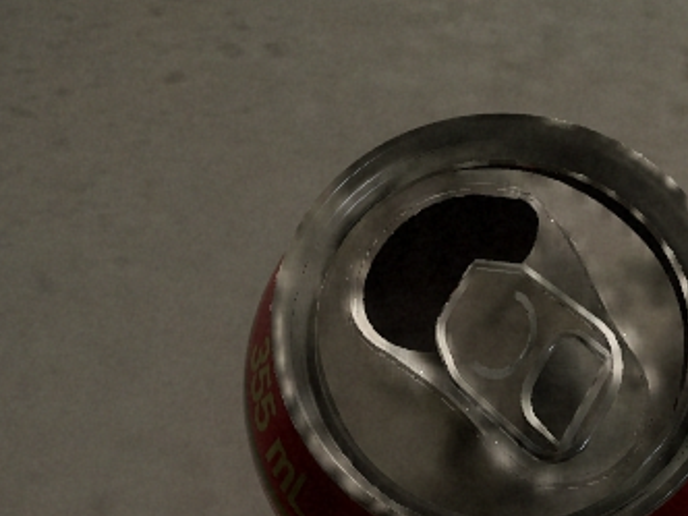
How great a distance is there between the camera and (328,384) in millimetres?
153

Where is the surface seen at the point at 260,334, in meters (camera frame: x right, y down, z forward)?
(-0.010, 0.009, 0.165)

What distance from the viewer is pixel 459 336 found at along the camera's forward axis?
151mm

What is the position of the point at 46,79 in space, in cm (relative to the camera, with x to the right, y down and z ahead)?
(-6.8, -4.2, 32.2)

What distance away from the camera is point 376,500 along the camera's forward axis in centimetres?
14.4

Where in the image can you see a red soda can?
(434, 465)

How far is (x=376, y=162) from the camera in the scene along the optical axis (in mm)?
162

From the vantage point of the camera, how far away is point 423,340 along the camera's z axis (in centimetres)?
23.5

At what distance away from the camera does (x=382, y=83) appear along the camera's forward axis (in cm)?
31.2

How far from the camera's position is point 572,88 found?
30.6 centimetres

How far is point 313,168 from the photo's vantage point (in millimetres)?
304
